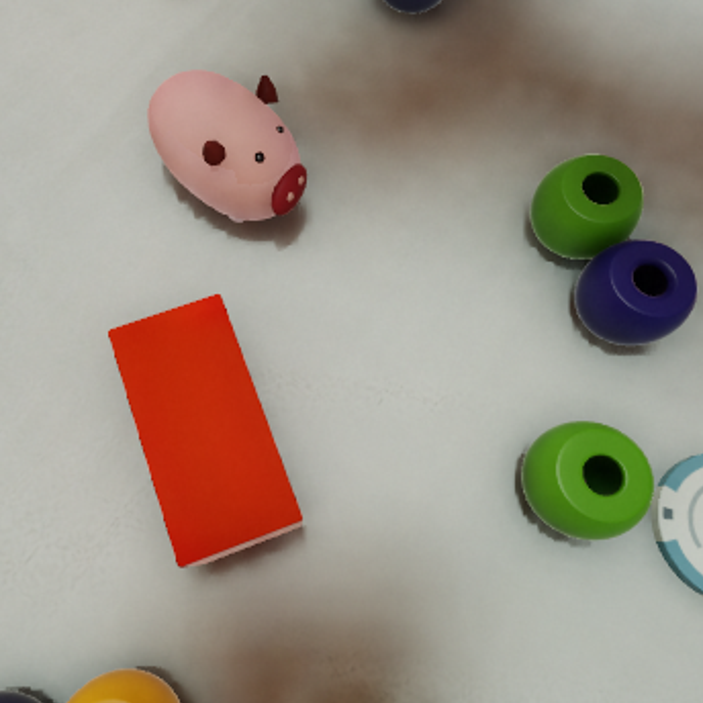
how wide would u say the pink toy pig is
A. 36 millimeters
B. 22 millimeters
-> A
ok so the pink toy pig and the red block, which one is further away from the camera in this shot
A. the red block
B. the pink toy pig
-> B
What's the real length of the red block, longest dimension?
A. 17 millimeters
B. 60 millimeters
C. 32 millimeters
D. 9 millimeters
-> B
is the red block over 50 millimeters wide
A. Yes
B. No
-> B
